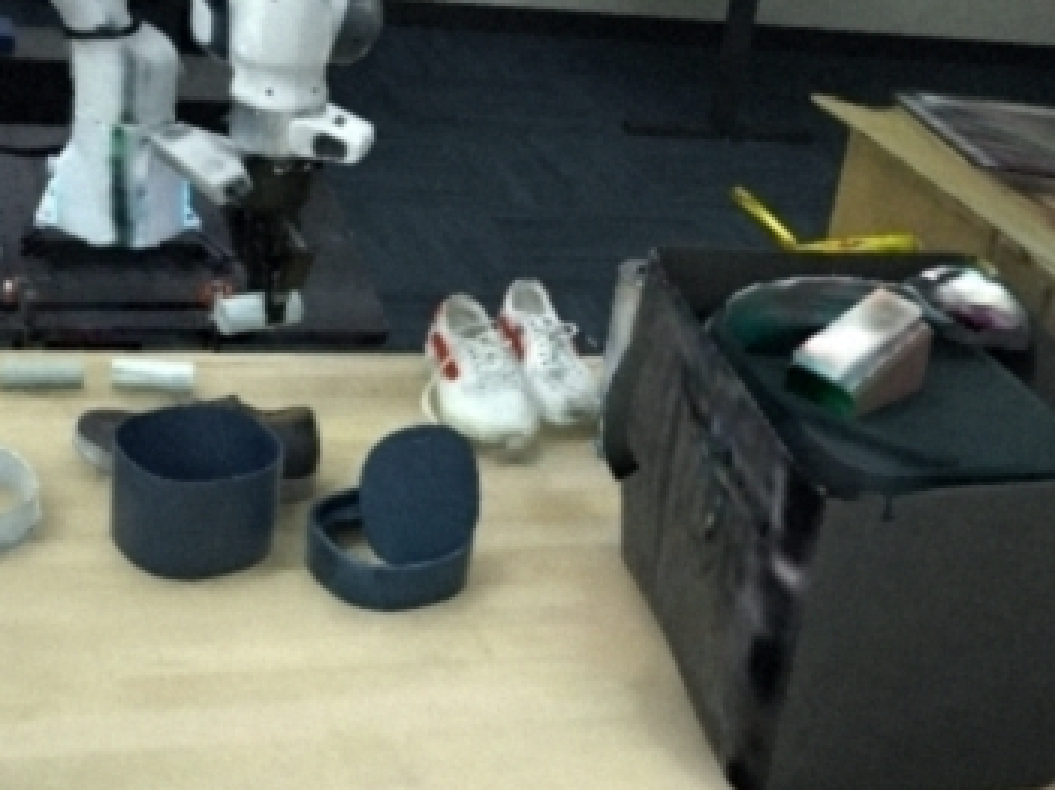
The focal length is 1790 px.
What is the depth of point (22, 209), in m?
2.180
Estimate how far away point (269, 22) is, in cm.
159.5
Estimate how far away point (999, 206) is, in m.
1.656
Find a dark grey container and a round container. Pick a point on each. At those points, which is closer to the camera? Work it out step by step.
Dark grey container: at (1002, 483), depth: about 127.7 cm
Round container: at (176, 502), depth: about 145.1 cm
Comparison: 127.7 < 145.1
Closer: dark grey container
